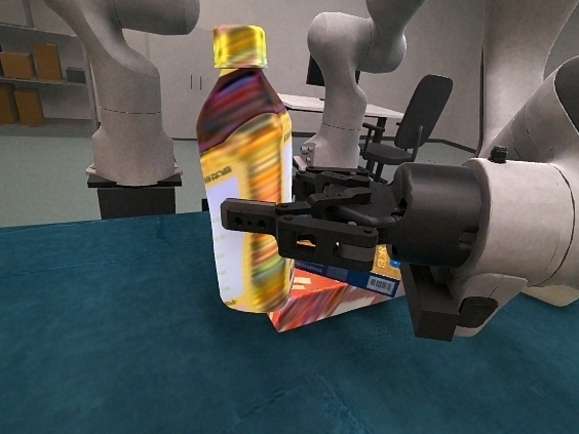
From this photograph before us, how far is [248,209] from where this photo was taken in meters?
0.21

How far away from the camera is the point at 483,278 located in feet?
0.64

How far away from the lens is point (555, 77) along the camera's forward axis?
0.22 metres

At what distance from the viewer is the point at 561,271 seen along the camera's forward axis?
181 mm

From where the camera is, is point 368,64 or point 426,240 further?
point 368,64

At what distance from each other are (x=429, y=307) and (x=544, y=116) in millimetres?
163

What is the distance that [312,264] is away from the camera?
0.37 m

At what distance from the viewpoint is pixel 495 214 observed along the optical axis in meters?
0.18

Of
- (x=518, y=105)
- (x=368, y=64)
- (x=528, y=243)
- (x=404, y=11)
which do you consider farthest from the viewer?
(x=368, y=64)

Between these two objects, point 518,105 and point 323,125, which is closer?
point 518,105

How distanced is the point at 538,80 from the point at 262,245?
1.181ft

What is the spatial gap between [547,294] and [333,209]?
18.31 inches

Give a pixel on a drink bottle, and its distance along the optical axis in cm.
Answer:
(261, 166), 20.4 cm

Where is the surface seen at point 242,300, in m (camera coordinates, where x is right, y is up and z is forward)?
(-0.037, -0.068, 0.254)

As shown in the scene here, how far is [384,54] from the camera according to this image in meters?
0.71

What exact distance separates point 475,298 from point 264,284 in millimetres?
154

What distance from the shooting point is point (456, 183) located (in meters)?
0.19

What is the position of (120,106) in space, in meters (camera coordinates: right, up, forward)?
(-0.308, 0.203, 0.583)
